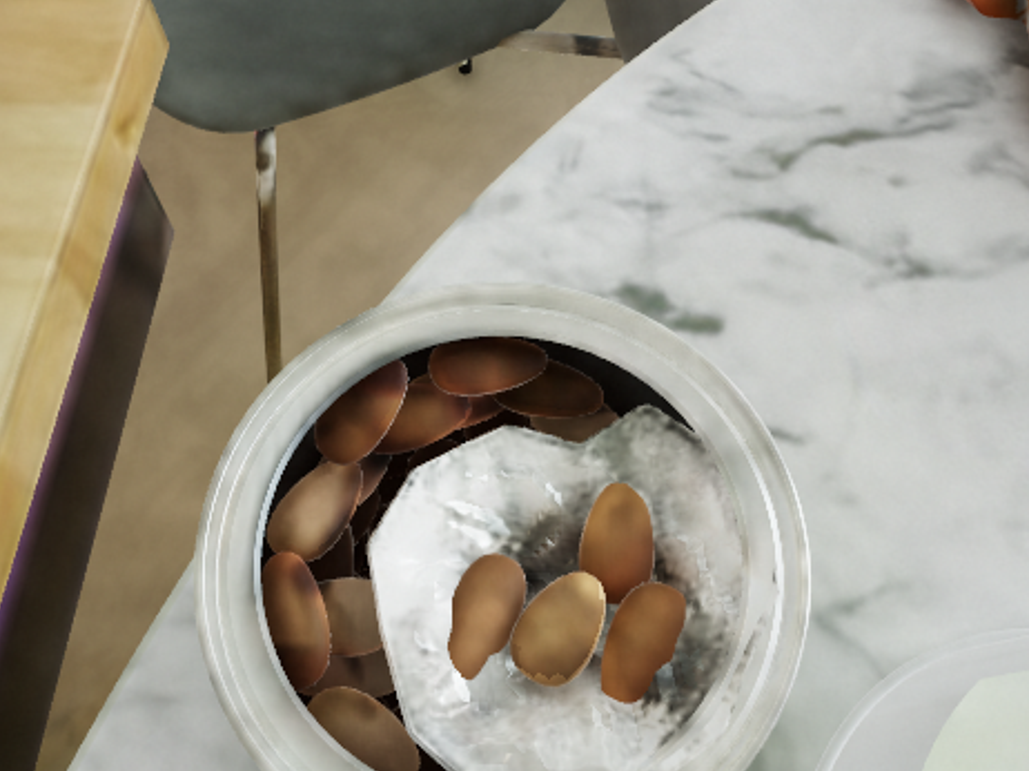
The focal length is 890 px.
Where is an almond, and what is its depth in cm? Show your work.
Location: (332, 506)
Endpoints: (294, 486), (342, 534)
Span in the image = sqrt((342 - 294)^2 + (534 - 486)^2) = 68 px
Physical span: about 1.1 cm
Depth = focal length * physical span / span in the image = 890 * 1.1 / 68 = 14.4 cm
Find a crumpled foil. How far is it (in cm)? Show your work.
Location: (417, 544)
Endpoints: (399, 697), (738, 528)
Span in the image = sqrt((738 - 399)^2 + (697 - 528)^2) = 379 px
Physical span: about 5.5 cm
Depth = focal length * physical span / span in the image = 890 * 5.5 / 379 = 12.9 cm
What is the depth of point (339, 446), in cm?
14.3
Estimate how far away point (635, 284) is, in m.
0.216
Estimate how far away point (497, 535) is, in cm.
14.4
